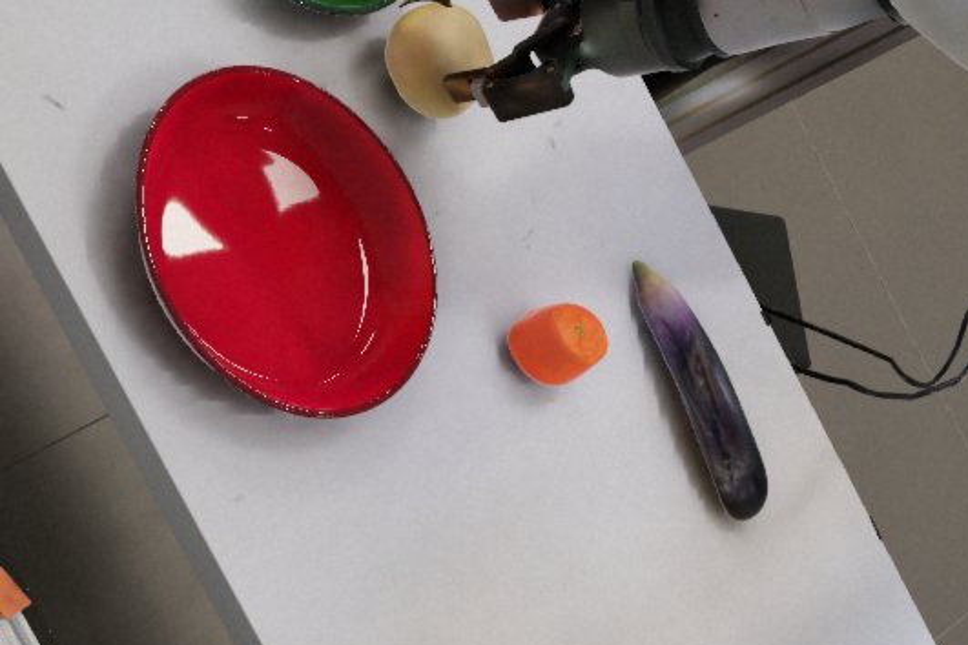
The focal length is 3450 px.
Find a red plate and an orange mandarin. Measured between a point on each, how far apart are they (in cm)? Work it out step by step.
Red plate: pixel (310, 246), depth ≈ 233.7 cm
Orange mandarin: pixel (553, 341), depth ≈ 241.9 cm
Offset in the image plane ≈ 17.2 cm
Depth offset = 241.9 − 233.7 = 8.2 cm
Straight-line distance = √(offset in the image plane² + depth offset²) = √(17.2² + 8.2²) = 19.1 cm
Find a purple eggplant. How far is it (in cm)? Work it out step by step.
Pixel: (742, 461)
Edges: (656, 273), (756, 515)
Apparent size = √((756 − 656)² + (515 − 273)²) = 262 px
True size ≈ 19.3 cm
Distance = focal length × true size ÷ apparent size = 3450 × 19.3 ÷ 262 = 254.1 cm
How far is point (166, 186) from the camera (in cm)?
226.7
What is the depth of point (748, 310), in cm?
264.3
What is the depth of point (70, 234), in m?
2.20
